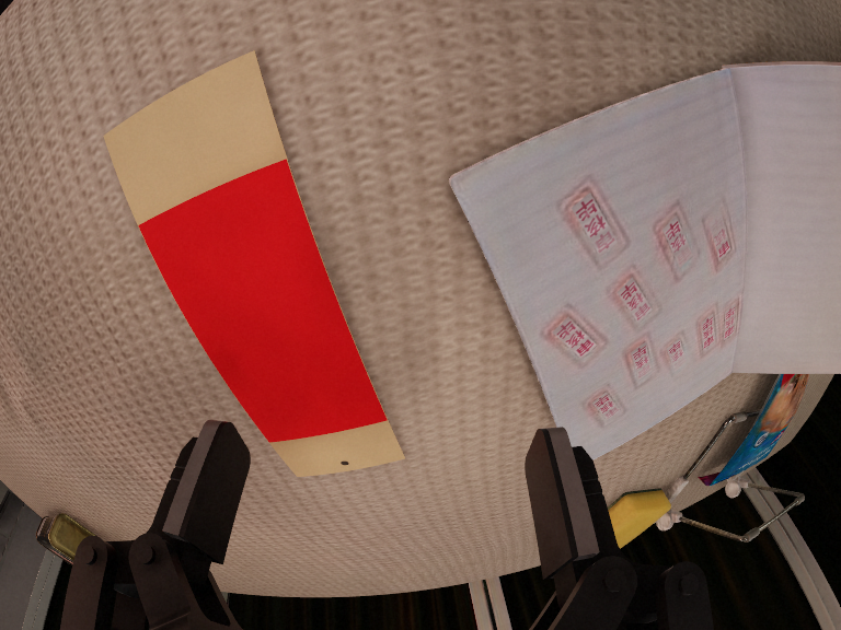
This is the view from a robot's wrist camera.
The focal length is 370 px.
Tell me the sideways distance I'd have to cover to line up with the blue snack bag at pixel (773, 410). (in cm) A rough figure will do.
Estimate: 33 cm to the right.
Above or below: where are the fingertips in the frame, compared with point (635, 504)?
The fingertips appear above point (635, 504) in the frame.
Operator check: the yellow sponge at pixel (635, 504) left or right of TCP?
Confirmed: right.
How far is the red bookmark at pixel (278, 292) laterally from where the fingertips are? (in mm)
Roughly 44 mm to the left.
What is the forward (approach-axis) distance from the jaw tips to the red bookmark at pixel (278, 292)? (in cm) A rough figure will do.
Roughly 5 cm ahead of the tips.
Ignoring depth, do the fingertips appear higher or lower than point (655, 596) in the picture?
The fingertips are higher in the picture.
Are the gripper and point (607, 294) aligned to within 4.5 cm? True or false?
False
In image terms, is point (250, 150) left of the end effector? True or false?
True
